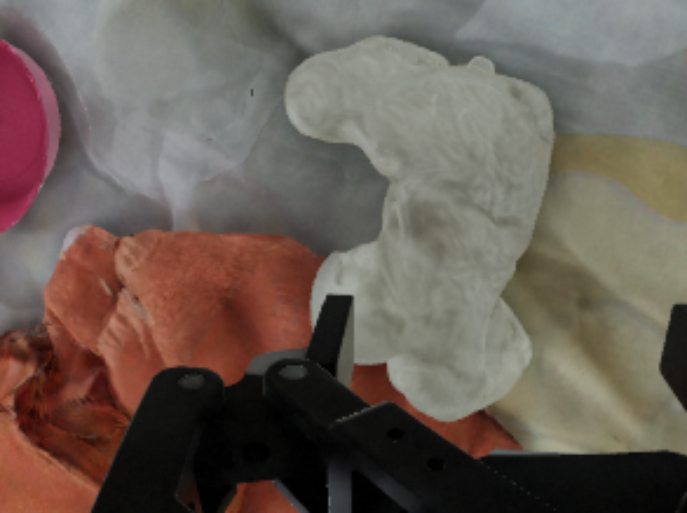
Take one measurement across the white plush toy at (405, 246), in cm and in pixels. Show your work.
Actual size ≈ 15.3 cm
Edge pixels: (391, 381), (426, 49)
Size in pixels = √((426 − 391)² + (381 − 49)²) = 334 px
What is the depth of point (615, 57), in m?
0.285
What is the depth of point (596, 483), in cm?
8.5
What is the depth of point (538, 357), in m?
0.330
